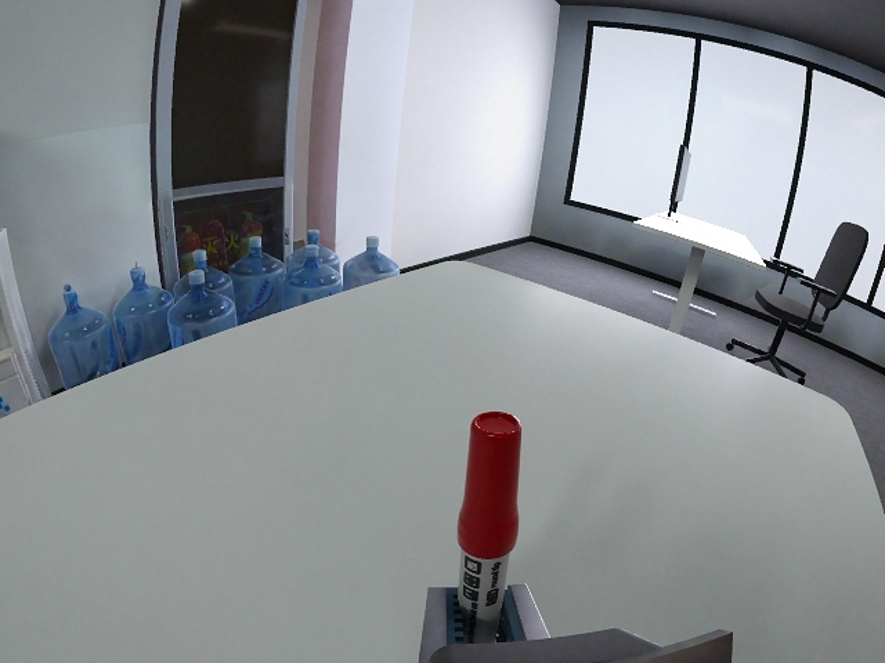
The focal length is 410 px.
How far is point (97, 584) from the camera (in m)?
0.139
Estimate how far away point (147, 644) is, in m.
0.122
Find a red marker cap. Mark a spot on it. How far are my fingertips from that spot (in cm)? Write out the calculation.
Where the fingertips would meet: pixel (477, 618), depth ≈ 10.1 cm
Red marker cap: pixel (499, 484), depth ≈ 7.6 cm
Forward = object depth − fingertip depth = 7.6 − 10.1 = -2.5 cm
Right of the fingertips ≈ 0.1 cm
Down from the fingertips ≈ -5.5 cm
Distance = √(forward² + right² + down²) = √((-2.5)² + 0.1² + (-5.5)²) = 6.0 cm
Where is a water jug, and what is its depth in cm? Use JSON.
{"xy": [85, 347], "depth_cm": 103.6}
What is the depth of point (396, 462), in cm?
27.5
